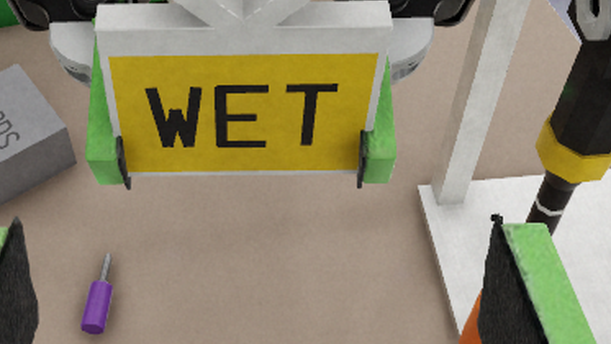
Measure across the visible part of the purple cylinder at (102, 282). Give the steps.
True size ~ 6.1 cm
Opposite edges: (91, 333), (109, 252)
Apparent size = sqrt((109 - 91)**2 + (333 - 252)**2) = 83 px
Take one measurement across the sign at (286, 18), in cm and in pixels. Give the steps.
True size ~ 6.2 cm
Opposite edges: (95, 20), (391, 17)
Apparent size = sqrt((391 - 95)**2 + (20 - 17)**2) = 296 px
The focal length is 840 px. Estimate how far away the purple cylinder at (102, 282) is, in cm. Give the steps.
Distance from the camera = focal length * true size / apparent size = 840 * 6.1 / 83 = 61.7 cm
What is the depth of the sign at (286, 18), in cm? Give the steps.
Distance from the camera = focal length * true size / apparent size = 840 * 6.2 / 296 = 17.6 cm
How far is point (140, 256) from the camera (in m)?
0.622
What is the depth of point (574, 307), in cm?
12.3
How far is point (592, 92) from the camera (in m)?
0.288
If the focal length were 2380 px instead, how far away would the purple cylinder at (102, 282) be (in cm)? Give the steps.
Distance from the camera = focal length * true size / apparent size = 2380 * 6.1 / 83 = 174.9 cm
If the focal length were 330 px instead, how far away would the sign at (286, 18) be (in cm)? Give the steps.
Distance from the camera = focal length * true size / apparent size = 330 * 6.2 / 296 = 6.9 cm
